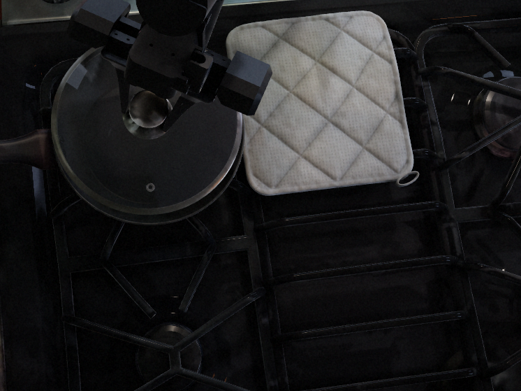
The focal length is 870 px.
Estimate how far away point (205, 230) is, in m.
0.931
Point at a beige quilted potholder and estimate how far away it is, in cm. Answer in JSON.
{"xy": [318, 133], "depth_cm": 95.4}
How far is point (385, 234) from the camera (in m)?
1.014
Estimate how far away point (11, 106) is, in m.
0.999
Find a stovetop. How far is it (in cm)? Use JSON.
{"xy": [459, 28], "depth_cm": 101.7}
